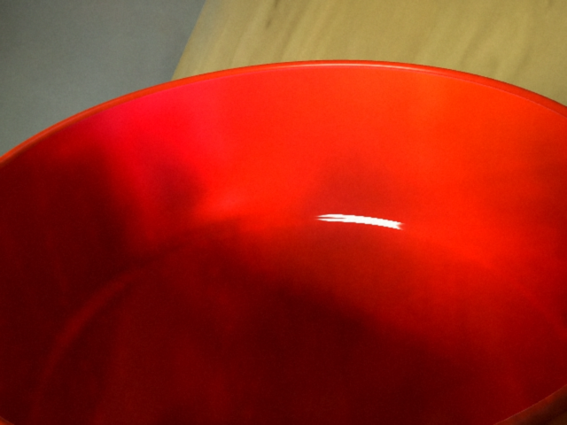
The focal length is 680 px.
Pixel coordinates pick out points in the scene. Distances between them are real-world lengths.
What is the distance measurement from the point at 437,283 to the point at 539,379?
25mm

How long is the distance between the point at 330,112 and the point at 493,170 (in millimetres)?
29

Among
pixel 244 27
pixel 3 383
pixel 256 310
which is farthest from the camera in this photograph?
pixel 244 27

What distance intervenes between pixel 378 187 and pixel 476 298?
2.5 centimetres

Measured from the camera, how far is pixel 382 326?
132 mm

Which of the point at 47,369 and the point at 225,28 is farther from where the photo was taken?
the point at 225,28

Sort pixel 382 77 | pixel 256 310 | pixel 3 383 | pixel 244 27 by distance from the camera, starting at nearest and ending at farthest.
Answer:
pixel 3 383
pixel 382 77
pixel 256 310
pixel 244 27

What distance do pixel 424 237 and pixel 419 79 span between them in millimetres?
28

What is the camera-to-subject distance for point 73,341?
10.5 cm

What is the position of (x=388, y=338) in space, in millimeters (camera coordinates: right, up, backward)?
(20, -24, -132)

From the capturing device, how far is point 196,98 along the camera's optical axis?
0.112 meters

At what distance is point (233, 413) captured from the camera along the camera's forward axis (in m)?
0.140

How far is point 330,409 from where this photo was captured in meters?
0.145

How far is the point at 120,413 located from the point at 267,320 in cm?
3.3

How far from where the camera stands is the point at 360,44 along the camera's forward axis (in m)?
0.373

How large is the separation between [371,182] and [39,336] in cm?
6.0

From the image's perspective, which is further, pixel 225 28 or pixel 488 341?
pixel 225 28

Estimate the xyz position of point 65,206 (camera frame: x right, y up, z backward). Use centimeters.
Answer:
(-3.3, 0.1, -10.2)

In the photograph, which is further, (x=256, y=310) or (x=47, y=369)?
(x=256, y=310)

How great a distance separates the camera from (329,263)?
0.422 ft

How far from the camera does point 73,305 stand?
10.6 cm

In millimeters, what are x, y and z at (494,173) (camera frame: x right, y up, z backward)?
(32, 6, -104)

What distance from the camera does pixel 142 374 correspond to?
0.121m
